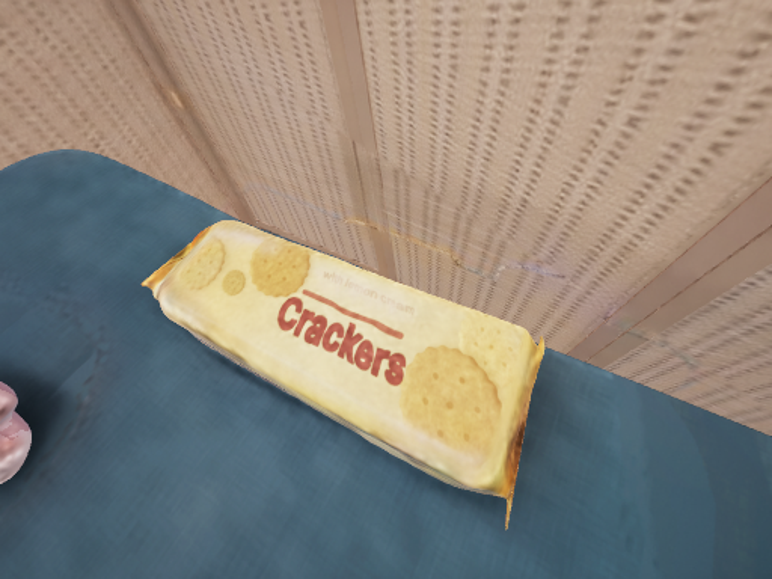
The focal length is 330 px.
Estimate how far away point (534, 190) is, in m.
0.438
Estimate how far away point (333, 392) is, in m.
0.120
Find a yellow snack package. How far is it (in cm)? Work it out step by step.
Location: (251, 288)
Edge pixels: (199, 233), (524, 433)
Size in pixels = sqrt((524 - 199)^2 + (433 - 233)^2) = 382 px
Physical size ≈ 17.5 cm
Distance from the camera = focal length * physical size / size in pixels = 330 * 17.5 / 382 = 15.1 cm
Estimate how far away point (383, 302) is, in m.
0.138
